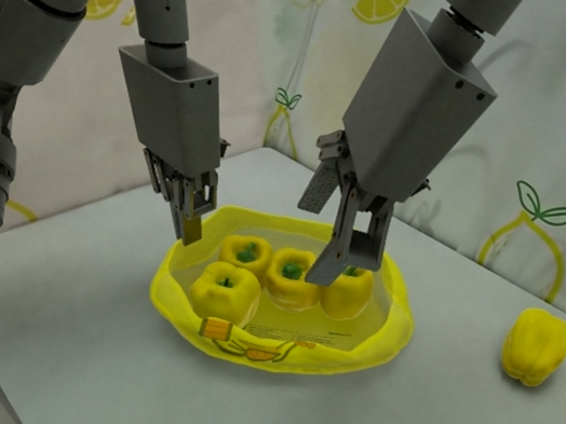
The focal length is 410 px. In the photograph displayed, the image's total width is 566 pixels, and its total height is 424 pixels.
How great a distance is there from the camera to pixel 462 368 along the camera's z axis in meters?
0.469

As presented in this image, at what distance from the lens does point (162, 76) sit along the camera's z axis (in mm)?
374

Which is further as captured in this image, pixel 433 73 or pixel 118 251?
pixel 118 251

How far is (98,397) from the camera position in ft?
1.502

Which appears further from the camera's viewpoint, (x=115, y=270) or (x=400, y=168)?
(x=115, y=270)

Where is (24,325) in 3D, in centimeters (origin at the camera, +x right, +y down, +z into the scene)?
(-29.5, 13.7, 53.9)

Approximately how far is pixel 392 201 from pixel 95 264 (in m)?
0.486

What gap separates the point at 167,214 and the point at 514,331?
0.563 meters

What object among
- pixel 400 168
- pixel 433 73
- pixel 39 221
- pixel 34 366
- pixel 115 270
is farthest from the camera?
pixel 39 221

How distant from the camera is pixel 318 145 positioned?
1.248ft

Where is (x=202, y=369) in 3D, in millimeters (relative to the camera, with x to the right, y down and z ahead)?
(-86, 182, 481)

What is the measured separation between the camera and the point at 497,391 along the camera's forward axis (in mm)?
442

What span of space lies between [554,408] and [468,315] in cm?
15.6

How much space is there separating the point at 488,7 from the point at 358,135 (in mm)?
114

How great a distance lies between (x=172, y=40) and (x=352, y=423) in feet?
1.341

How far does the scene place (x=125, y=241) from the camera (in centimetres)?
67.0

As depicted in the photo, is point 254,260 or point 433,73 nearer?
point 433,73

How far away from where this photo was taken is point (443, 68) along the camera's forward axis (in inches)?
8.40

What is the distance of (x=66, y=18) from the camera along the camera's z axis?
14.14 inches

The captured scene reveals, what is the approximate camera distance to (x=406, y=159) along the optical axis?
0.252 m

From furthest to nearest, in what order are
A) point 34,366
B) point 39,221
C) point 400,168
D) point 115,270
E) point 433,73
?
point 39,221
point 115,270
point 34,366
point 400,168
point 433,73

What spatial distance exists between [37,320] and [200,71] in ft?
1.214

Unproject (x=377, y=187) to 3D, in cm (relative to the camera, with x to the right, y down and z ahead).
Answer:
(6.6, -1.6, 26.9)
